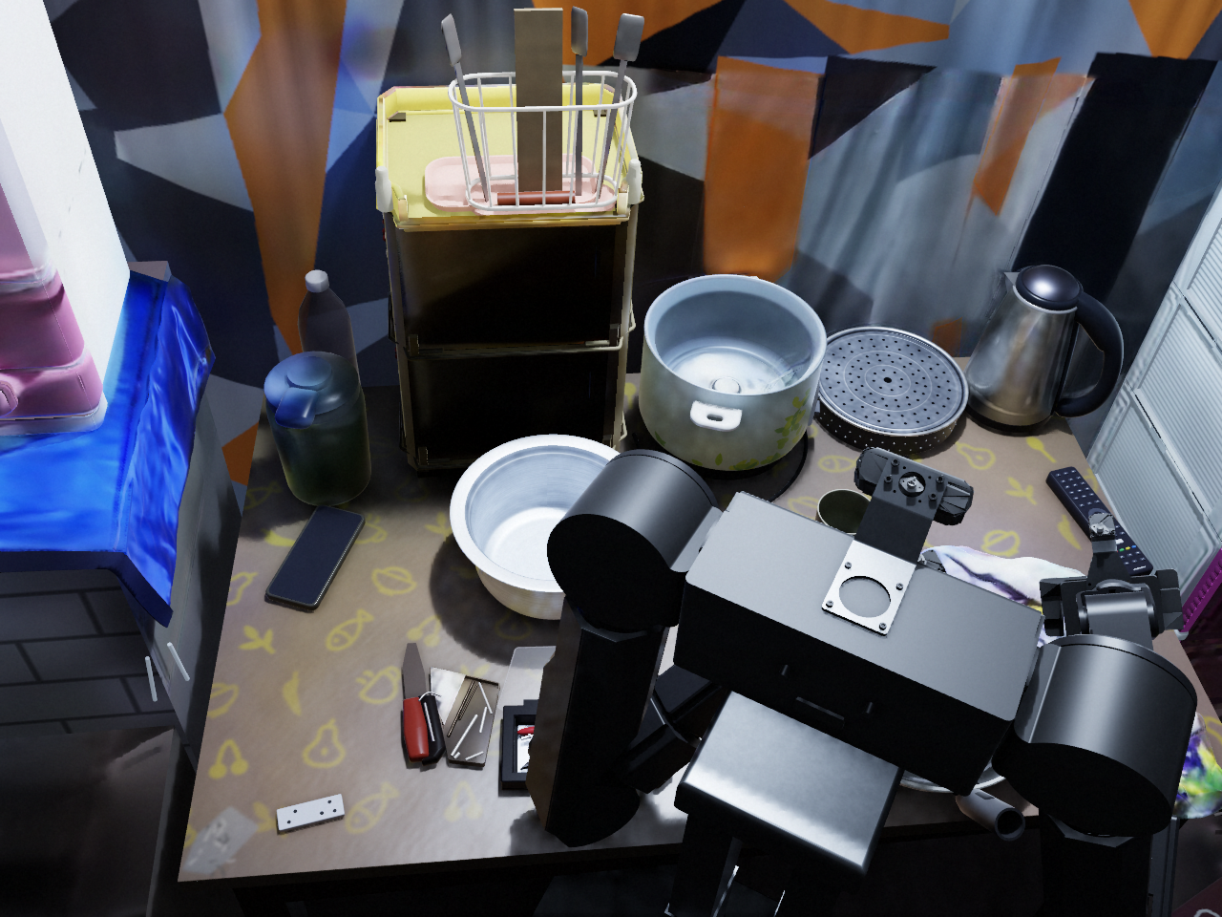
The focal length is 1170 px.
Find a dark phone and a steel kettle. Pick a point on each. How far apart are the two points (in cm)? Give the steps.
Dark phone: at (317, 544), depth: about 155.3 cm
Steel kettle: at (1036, 309), depth: about 163.0 cm
Difference across the image: about 103.5 cm
Depth difference = 163.0 - 155.3 = 7.7 cm
Total distance = sqrt(difference across the image^2 + depth difference^2) = sqrt(103.5^2 + 7.7^2) = 103.8 cm
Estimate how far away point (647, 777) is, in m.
1.20
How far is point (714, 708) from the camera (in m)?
1.19
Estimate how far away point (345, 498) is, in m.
1.61
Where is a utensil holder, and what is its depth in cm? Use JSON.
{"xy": [452, 186], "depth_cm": 139.3}
